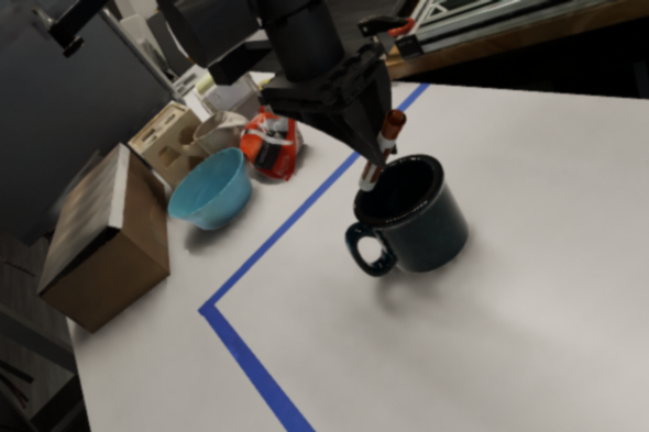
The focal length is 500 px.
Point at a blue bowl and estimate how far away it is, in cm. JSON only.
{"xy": [217, 201], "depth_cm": 85.7}
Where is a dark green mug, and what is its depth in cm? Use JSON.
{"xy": [428, 205], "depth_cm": 49.4}
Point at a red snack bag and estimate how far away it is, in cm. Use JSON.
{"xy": [274, 146], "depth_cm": 89.0}
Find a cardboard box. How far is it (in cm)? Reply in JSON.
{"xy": [127, 263], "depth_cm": 88.1}
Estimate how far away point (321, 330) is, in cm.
59.9
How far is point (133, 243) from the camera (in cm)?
86.3
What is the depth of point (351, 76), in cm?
41.3
